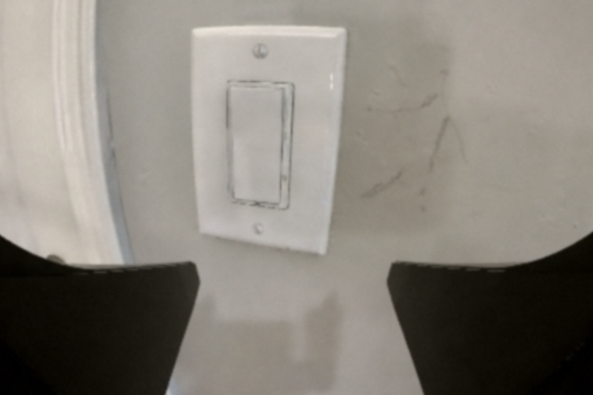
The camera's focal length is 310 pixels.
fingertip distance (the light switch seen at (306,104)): 78 mm
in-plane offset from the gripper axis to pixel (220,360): 64 mm to the left, then 177 mm down
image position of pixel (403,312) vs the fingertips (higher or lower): lower
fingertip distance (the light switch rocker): 69 mm
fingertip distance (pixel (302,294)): 91 mm
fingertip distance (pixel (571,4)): 198 mm
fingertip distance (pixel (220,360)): 195 mm
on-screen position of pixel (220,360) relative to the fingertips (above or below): below
